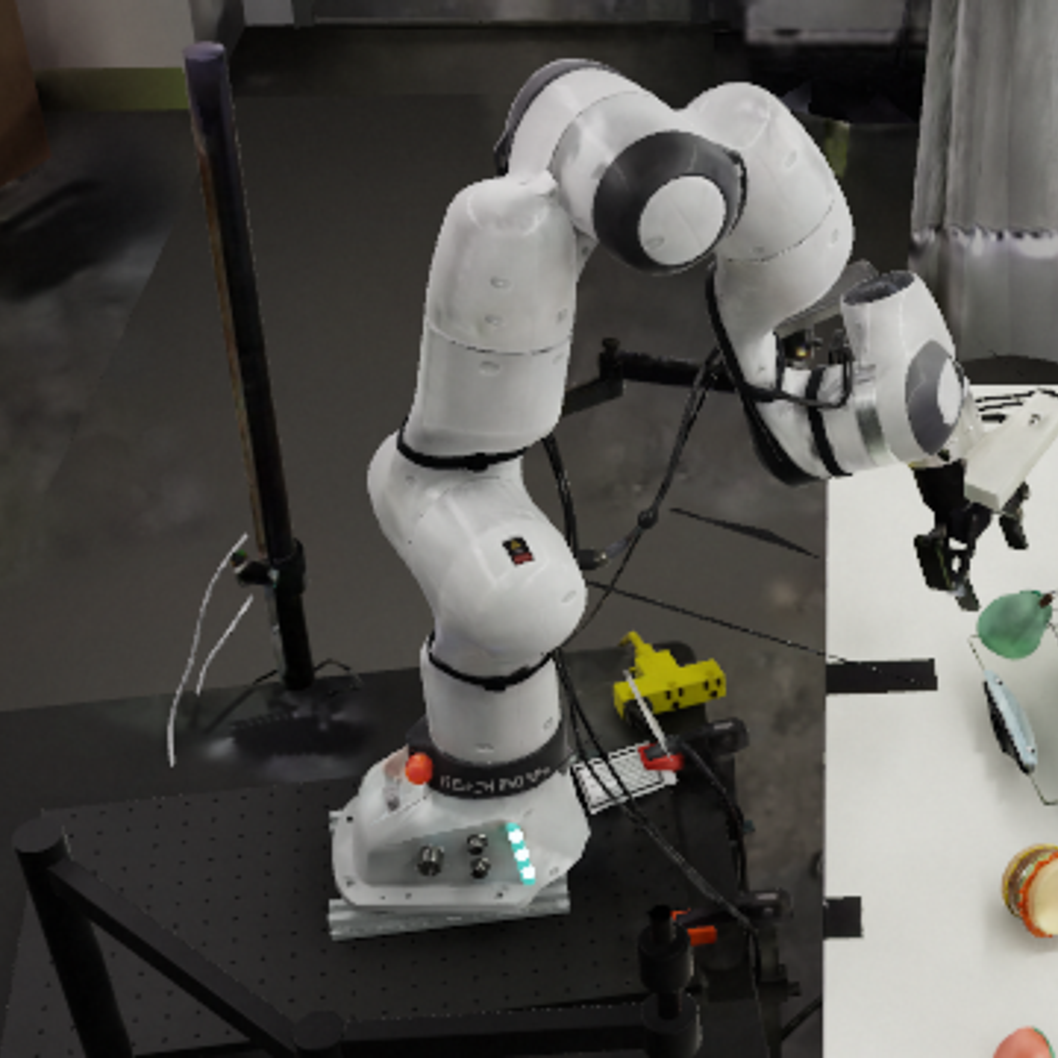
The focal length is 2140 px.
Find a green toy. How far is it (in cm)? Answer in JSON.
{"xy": [1015, 636], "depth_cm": 207.9}
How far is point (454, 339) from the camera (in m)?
1.564
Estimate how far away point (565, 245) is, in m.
1.556
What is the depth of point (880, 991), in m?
1.842
